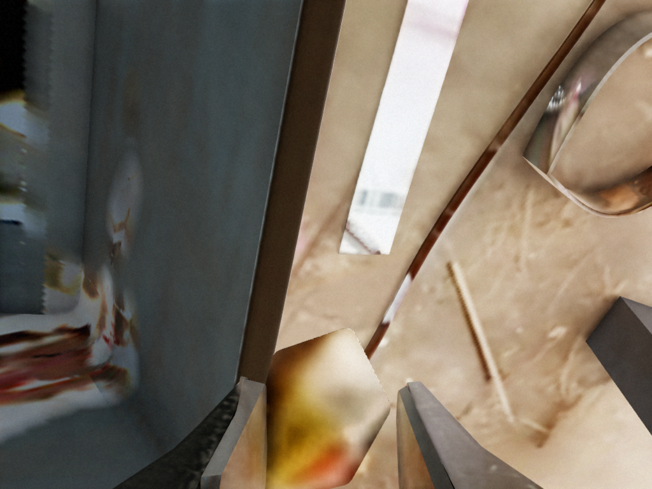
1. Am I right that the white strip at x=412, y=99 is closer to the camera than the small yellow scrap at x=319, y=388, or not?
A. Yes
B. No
B
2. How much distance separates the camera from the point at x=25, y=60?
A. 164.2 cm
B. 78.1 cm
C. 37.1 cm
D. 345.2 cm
C
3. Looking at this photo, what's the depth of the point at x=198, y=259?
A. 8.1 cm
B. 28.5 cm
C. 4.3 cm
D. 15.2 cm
B
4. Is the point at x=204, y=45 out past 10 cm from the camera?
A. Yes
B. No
A
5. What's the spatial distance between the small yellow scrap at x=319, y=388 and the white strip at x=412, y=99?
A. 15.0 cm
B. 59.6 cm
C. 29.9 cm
C
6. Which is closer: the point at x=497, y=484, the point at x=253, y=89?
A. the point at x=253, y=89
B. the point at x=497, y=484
B
